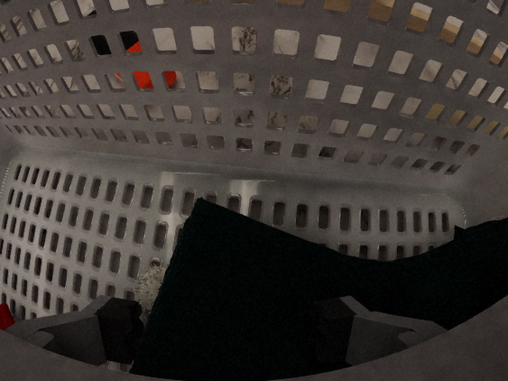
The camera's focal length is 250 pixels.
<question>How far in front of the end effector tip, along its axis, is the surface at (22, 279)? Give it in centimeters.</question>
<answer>2.2 centimeters</answer>
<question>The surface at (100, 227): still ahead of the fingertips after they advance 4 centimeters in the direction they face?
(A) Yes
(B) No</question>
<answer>B</answer>
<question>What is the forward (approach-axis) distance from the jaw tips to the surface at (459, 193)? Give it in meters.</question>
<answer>0.009 meters</answer>
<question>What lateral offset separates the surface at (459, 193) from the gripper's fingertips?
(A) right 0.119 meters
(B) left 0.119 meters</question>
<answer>A</answer>
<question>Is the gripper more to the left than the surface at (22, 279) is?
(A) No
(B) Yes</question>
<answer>A</answer>
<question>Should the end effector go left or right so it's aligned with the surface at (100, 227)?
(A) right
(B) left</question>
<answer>B</answer>
